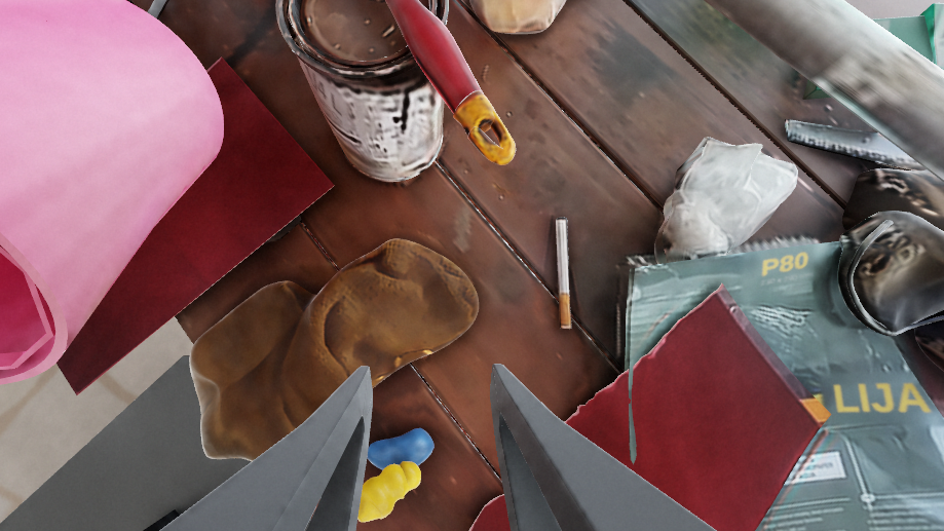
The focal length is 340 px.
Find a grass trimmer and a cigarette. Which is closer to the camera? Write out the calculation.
Grass trimmer: at (865, 88), depth ~ 14.5 cm
Cigarette: at (560, 234), depth ~ 24.4 cm
Comparison: 14.5 < 24.4
Closer: grass trimmer
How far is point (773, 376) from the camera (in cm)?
21.9
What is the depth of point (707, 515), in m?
0.21
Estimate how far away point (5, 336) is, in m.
0.11
